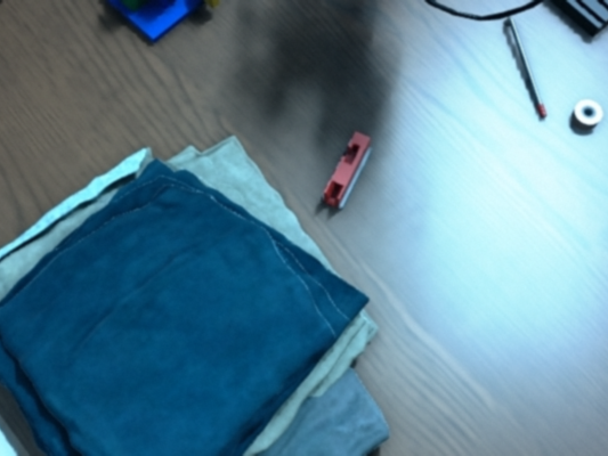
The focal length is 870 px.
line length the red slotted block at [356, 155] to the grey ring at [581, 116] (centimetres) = 25.4
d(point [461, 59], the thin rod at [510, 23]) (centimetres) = 7.1
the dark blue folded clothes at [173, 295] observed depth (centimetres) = 76.4
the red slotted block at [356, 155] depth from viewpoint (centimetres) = 90.5
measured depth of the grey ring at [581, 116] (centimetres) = 94.1
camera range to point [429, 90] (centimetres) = 96.6
